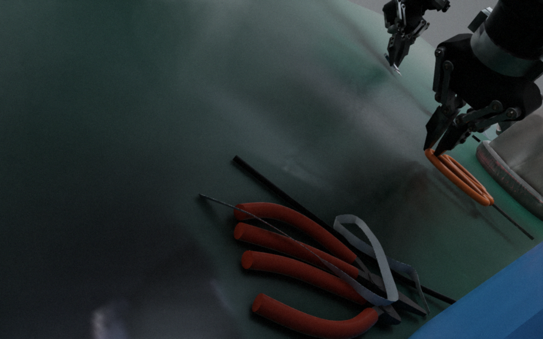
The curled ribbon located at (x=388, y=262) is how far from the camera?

26.2 centimeters

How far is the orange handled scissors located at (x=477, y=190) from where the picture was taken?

47.7 centimeters

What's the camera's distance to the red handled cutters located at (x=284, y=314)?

17.6 centimeters

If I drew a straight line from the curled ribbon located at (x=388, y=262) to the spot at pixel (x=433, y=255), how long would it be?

8.0 centimeters

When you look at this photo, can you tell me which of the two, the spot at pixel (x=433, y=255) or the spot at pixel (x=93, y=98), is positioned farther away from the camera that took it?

the spot at pixel (x=433, y=255)

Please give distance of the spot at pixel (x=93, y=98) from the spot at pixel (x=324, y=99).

27.2 centimeters

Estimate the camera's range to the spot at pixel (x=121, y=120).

21.8 centimeters

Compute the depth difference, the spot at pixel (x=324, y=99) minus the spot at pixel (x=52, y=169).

28.4 centimeters

